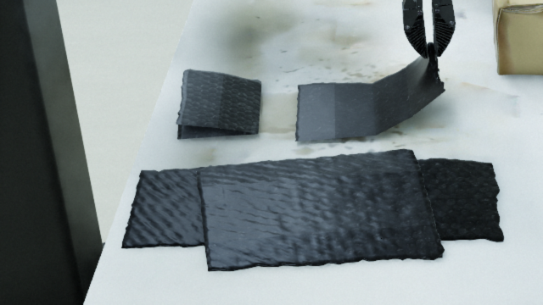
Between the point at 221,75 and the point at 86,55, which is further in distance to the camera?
the point at 86,55

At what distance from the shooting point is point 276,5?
1907mm

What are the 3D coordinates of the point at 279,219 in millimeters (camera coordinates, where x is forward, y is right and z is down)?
(1399, 9, 77)

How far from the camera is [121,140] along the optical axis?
300.1 centimetres

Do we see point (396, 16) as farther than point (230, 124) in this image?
Yes

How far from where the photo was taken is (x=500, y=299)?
4.134ft

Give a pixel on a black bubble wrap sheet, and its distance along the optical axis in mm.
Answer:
(317, 116), 1586 mm

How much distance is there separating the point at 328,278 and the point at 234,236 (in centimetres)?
12.9

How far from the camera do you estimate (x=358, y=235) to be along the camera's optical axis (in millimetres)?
1362

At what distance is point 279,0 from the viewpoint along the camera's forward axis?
1.922m

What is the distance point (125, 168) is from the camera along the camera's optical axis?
2.891 m

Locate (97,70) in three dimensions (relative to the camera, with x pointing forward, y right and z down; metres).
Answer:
(3.321, -0.471, -0.222)

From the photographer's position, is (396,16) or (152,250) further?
(396,16)

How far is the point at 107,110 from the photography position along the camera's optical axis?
3.131 meters

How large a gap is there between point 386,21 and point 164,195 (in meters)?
0.524

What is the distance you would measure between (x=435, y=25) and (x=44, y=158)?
583mm

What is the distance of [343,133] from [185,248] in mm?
284

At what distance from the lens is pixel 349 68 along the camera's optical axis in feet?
5.606
